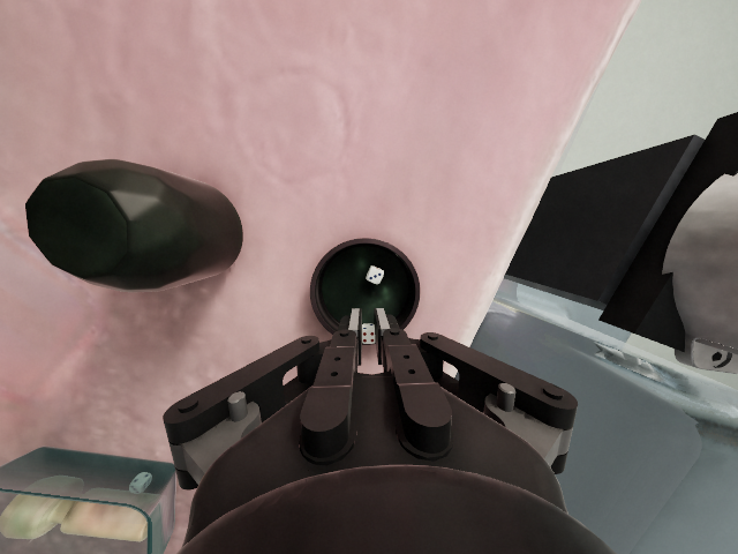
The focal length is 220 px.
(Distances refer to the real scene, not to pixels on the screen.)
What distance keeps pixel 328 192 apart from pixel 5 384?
1.072ft

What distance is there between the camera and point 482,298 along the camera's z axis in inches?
7.30

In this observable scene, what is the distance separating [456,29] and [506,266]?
0.565 feet

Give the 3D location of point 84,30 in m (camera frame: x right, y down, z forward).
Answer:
(-0.186, -0.161, 0.145)

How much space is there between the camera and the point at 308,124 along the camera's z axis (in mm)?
158

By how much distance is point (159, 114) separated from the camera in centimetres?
15.5

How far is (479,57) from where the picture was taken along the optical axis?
154mm

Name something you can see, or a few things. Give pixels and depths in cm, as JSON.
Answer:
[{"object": "black dice shaker", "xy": [182, 218], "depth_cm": 11.8}]

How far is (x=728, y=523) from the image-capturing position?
0.204 m

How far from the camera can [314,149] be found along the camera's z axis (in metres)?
0.162

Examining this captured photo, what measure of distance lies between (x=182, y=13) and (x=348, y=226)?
172 mm

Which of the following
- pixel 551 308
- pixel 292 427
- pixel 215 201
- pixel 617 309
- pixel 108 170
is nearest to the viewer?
pixel 292 427

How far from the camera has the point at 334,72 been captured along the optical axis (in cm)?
15.3

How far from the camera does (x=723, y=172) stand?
6.05 inches

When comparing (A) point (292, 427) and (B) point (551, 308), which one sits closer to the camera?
(A) point (292, 427)

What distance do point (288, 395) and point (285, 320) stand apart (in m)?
0.095

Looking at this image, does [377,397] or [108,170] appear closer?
[377,397]

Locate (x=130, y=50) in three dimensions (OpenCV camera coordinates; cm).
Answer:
(-15.9, -15.1, 14.8)
